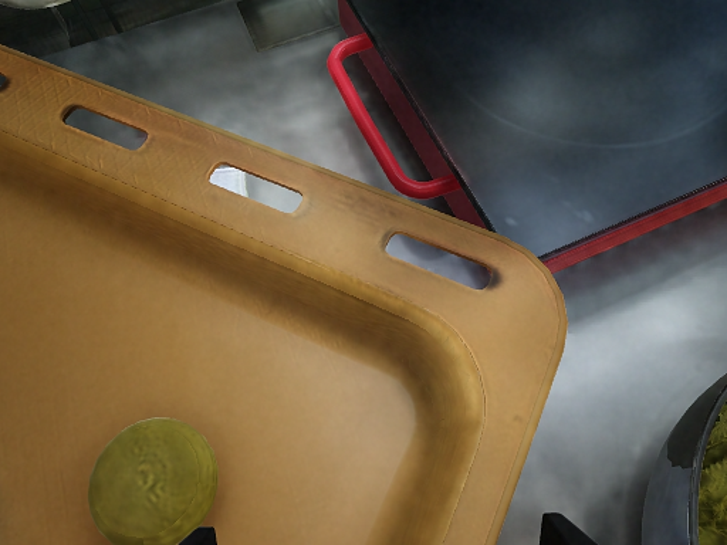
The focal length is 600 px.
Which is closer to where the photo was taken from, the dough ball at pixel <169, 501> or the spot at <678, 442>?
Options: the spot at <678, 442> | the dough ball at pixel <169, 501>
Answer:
the dough ball at pixel <169, 501>
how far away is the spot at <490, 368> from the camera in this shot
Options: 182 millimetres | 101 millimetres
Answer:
182 millimetres
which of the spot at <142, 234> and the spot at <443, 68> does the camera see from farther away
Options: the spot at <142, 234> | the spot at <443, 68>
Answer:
the spot at <443, 68>
